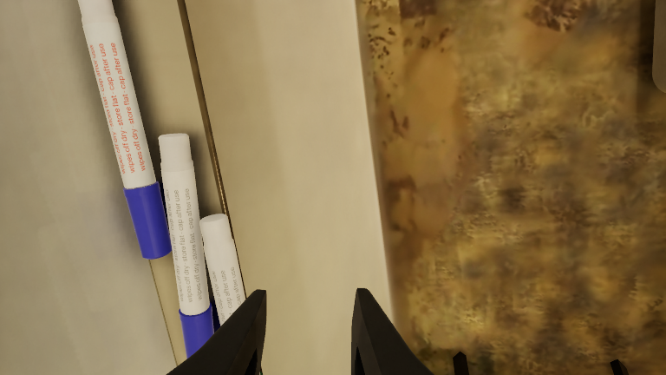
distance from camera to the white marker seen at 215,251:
209 mm
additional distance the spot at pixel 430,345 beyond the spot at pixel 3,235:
960 mm
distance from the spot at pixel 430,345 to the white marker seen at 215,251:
1053 mm
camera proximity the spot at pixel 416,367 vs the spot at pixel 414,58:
The spot at pixel 416,367
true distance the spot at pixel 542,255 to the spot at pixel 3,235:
1042 mm
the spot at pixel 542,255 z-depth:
983 mm
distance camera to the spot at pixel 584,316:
995 mm
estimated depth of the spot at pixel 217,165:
212 mm
